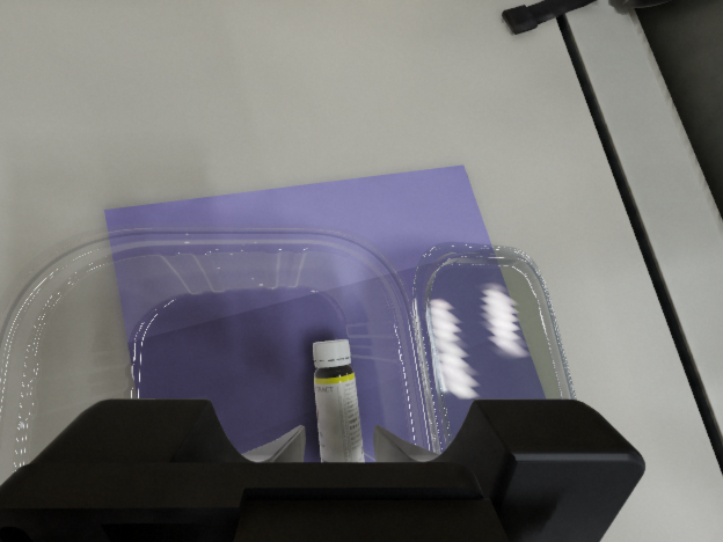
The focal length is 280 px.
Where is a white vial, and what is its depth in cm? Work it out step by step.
Position in the image: (341, 389)
Opposite edges: (317, 417), (358, 412)
Apparent span = sqrt((358 - 317)^2 + (417 - 412)^2) = 41 px
Physical span ≈ 2.3 cm
Depth = focal length * physical span / apparent span = 280 * 2.3 / 41 = 15.7 cm
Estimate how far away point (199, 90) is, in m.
0.194
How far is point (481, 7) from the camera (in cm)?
29.8
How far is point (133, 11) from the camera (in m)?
0.193
